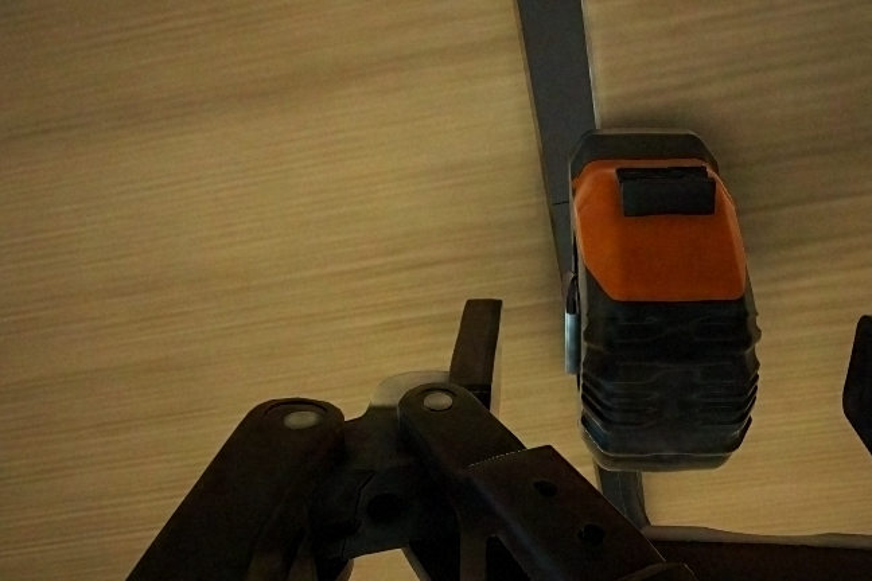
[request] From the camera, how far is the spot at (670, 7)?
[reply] 19.7 cm
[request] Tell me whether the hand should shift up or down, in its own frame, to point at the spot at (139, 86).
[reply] up
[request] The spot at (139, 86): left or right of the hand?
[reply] left
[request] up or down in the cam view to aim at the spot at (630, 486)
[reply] down
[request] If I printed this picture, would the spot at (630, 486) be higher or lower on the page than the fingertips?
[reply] lower
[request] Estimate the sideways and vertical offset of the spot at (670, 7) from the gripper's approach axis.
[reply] 0.4 cm right, 6.0 cm up
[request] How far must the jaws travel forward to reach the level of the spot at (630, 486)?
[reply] 5.1 cm
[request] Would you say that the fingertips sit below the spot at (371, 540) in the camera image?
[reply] no
